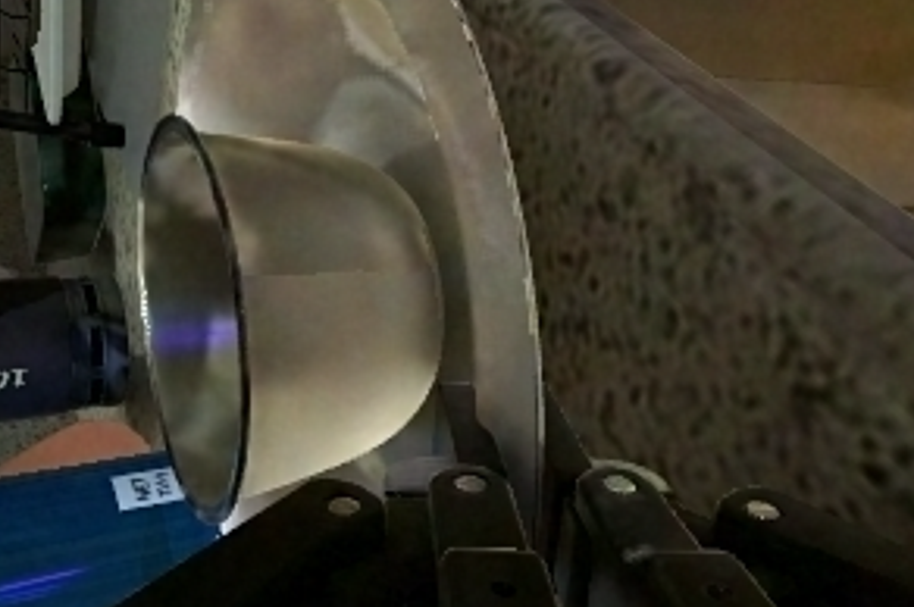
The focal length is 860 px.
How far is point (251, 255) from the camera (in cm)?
18.3
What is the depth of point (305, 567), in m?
0.105
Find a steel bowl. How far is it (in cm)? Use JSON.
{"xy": [258, 367], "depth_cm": 18.1}
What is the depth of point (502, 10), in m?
0.217
